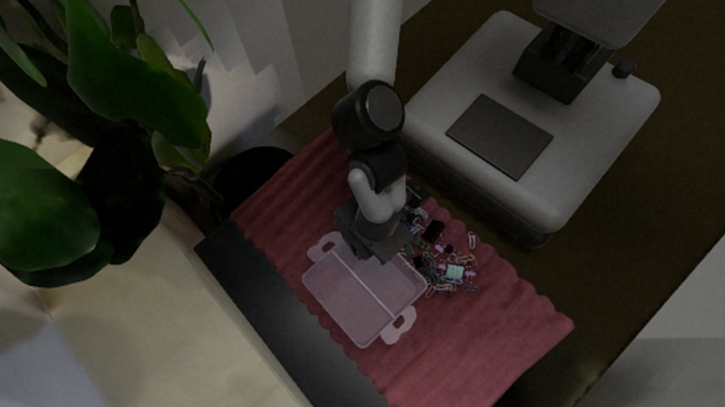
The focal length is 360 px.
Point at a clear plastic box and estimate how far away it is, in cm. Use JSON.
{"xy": [386, 295], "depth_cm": 58.3}
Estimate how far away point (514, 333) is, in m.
0.551
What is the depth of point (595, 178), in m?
0.801
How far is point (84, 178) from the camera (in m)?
0.350
